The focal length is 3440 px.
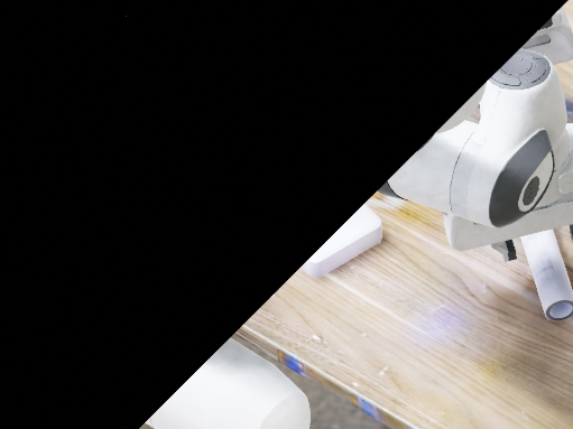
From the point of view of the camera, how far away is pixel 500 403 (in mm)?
3636

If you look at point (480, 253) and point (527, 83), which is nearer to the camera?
point (527, 83)

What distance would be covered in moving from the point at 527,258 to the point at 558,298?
8.1cm

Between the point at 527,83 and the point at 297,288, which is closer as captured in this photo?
the point at 527,83

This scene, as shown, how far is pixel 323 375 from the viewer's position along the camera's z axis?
3.673 m

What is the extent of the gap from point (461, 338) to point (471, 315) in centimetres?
3.5

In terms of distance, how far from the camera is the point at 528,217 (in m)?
3.646

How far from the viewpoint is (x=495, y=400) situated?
3.639 m

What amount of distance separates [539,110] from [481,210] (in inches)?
4.67

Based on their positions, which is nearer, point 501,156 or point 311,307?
point 501,156

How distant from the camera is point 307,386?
4.769 m

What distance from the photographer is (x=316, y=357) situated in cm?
368.6

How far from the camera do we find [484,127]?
347.2 centimetres

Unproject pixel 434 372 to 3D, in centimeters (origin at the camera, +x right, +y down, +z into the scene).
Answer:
(15.8, 16.8, 366.7)

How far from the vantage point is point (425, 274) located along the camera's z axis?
375.7cm

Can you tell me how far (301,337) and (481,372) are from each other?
20.0 centimetres

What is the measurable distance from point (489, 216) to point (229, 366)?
1.398ft

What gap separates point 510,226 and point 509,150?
0.204 metres

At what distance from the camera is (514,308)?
3.721 metres

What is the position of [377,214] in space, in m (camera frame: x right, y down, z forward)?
(0.101, 0.000, 3.818)

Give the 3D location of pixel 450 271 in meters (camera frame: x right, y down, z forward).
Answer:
(0.179, 0.062, 3.759)
